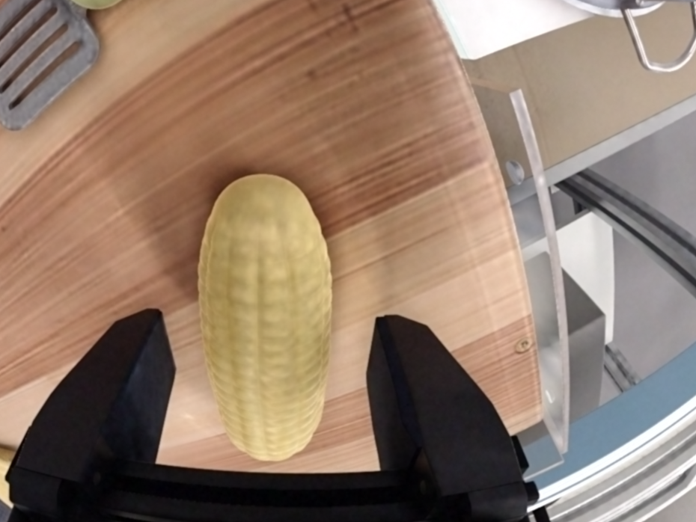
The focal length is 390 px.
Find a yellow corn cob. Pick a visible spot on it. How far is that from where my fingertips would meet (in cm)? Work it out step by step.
Where the fingertips would meet: at (270, 354), depth: about 9.6 cm
Yellow corn cob: at (241, 259), depth: about 7.6 cm
Forward = object depth - fingertip depth = 7.6 - 9.6 = -2.0 cm
Right of the fingertips: about -0.4 cm
Down from the fingertips: about -2.3 cm
Straight-line distance = sqrt(forward^2 + right^2 + down^2) = sqrt((-2.0)^2 + (-0.4)^2 + (-2.3)^2) = 3.1 cm
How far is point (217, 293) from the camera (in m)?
0.080
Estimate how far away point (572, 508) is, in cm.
30.3
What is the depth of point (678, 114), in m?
0.173
